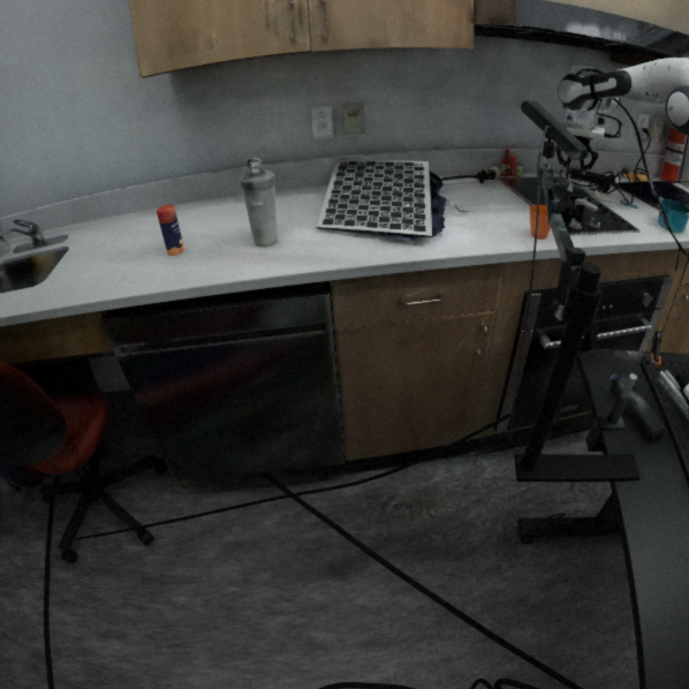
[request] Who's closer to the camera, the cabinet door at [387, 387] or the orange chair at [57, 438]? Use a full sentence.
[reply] Between the orange chair at [57, 438] and the cabinet door at [387, 387], the nearer to the camera turns out to be the orange chair.
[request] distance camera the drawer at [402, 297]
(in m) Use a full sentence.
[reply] The drawer at [402, 297] appears at a camera distance of 1.15 m.
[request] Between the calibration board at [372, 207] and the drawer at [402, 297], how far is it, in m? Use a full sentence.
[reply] The distance of the drawer at [402, 297] from the calibration board at [372, 207] is about 0.28 m.
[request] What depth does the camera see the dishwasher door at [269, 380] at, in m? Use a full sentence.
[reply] The camera sees the dishwasher door at [269, 380] at a depth of 1.24 m.
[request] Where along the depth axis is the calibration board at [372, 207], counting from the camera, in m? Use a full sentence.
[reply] The camera's distance to the calibration board at [372, 207] comes out to 1.23 m.
